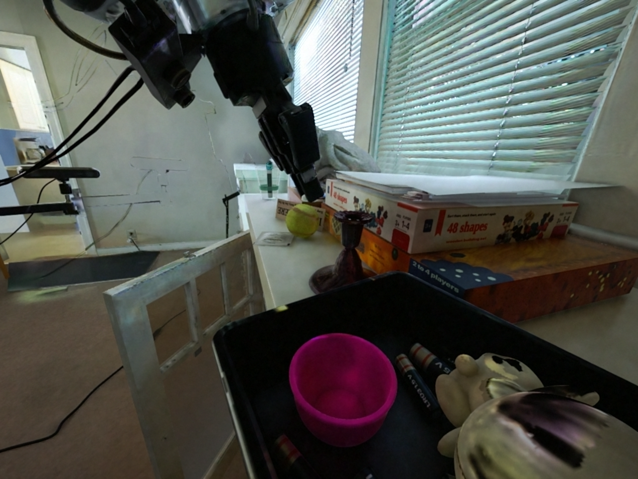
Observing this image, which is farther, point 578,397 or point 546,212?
point 546,212

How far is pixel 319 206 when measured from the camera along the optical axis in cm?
54.3

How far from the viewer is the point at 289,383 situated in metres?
0.17

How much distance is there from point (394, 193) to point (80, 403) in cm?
181.3

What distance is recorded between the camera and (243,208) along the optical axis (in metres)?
1.60

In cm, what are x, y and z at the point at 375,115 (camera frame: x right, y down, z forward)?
(19.8, -43.6, 85.0)

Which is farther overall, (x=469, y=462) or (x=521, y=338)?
(x=521, y=338)

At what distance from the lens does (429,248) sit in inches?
10.58

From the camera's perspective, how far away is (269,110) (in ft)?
0.80

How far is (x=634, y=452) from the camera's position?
6.8 centimetres

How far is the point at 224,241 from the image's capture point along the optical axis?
0.73 m

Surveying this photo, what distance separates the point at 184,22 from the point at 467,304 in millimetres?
333

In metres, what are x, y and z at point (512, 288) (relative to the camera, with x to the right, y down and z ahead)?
(0.173, 0.043, 0.216)

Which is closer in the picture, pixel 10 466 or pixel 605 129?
pixel 605 129

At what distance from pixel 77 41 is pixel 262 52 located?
128 mm

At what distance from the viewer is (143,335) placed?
1.694 ft

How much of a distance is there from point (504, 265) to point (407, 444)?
196 millimetres
